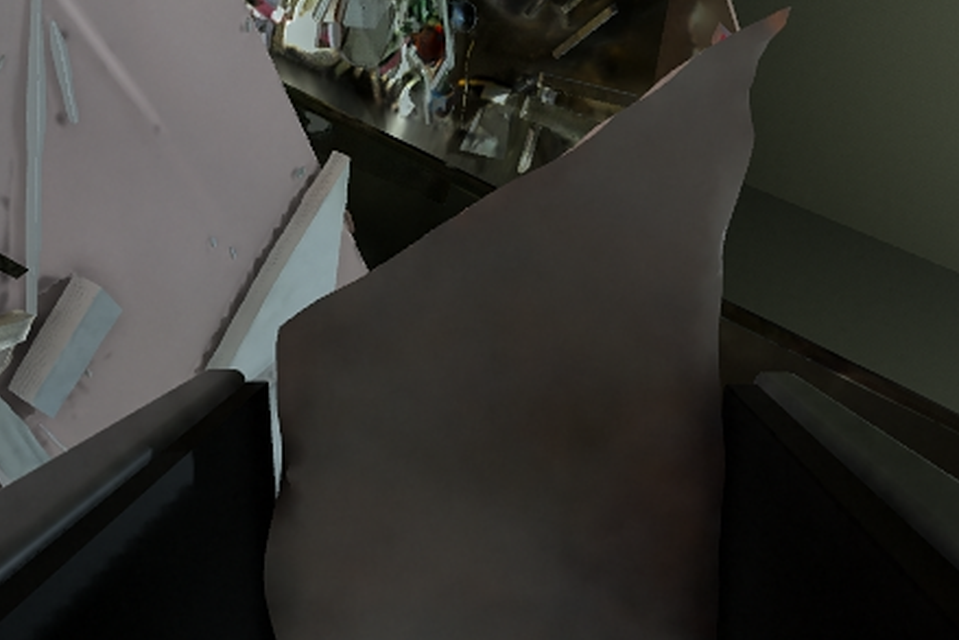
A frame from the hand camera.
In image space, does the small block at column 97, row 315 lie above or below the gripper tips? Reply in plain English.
In the picture, the small block at column 97, row 315 is above the gripper tips.
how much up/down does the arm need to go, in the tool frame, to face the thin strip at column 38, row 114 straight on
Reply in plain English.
In the gripper's frame, the thin strip at column 38, row 114's up/down displacement from the approach line is 5.0 centimeters up.
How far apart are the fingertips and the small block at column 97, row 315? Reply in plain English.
The small block lies roughly 34.7 centimeters from the fingertips.
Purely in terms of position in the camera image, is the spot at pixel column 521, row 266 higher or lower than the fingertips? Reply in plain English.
The spot at pixel column 521, row 266 is higher in the camera image.
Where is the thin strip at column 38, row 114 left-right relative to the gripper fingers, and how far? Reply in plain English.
The lateral shift required before the jaws line up with the thin strip at column 38, row 114 is 16.6 centimeters left.
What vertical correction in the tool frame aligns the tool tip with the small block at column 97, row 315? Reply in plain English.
For the arm to point straight at the small block at column 97, row 315, its up/down shift in the gripper frame is 2.8 centimeters down.
